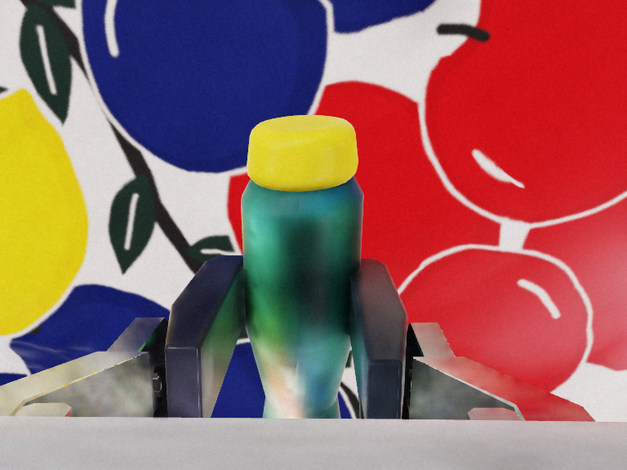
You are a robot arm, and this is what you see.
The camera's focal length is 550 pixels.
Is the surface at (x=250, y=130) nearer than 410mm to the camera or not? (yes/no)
Yes.

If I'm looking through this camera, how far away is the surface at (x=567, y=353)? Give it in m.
Approximately 0.289m.

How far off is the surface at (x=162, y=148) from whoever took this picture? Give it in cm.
Maybe 25.9cm.

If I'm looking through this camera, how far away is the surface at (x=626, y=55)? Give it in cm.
Looks like 23.3cm.

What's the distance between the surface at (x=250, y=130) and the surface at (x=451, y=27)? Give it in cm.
It comes to 9.9cm.

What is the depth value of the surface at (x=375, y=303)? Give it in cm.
That's 10.5cm.

